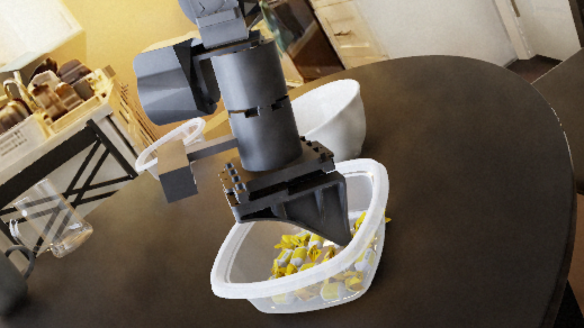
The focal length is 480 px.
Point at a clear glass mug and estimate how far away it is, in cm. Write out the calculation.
Position in the image: (38, 206)
Edge pixels: (19, 196), (70, 251)
Apparent size = sqrt((70 - 19)^2 + (251 - 196)^2) = 75 px
Actual size: about 15.8 cm
Distance = focal length * actual size / apparent size = 480 * 15.8 / 75 = 101.1 cm
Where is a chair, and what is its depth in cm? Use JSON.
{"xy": [79, 143], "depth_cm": 164.5}
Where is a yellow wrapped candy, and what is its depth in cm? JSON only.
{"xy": [298, 254], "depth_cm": 48.9}
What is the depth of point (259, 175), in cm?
40.5
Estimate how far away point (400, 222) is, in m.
0.467
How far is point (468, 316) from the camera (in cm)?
33.5
